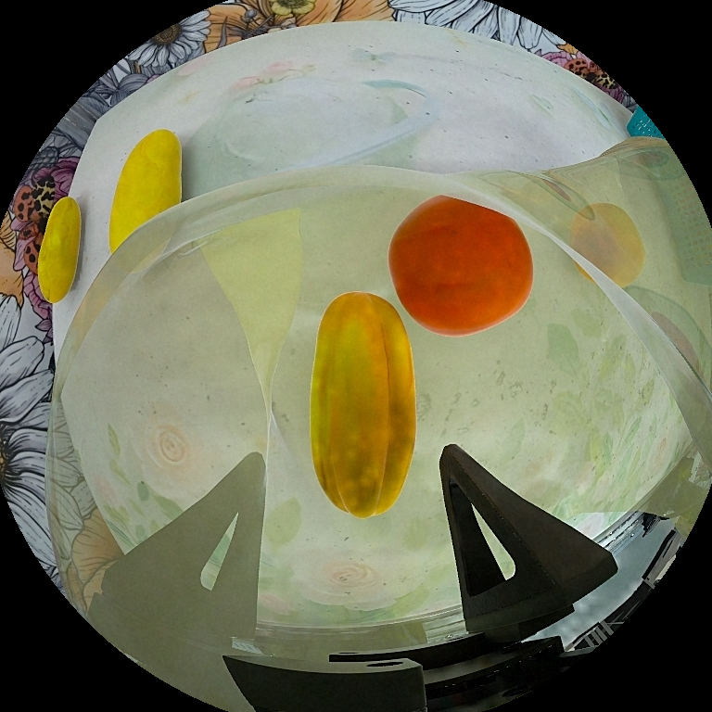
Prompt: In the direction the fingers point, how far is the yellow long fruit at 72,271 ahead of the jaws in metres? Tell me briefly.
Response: 0.096 m.

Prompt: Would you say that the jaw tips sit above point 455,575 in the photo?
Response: Yes.

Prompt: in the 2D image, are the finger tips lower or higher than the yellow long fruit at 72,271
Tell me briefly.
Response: The finger tips are lower in the 2D image.

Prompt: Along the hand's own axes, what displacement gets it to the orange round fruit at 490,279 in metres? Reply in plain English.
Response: 0.051 m to the right, 0.068 m up and 0.021 m forward, relative to the hand.

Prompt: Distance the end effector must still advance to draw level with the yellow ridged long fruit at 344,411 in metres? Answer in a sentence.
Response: I'd say 0.013 m.

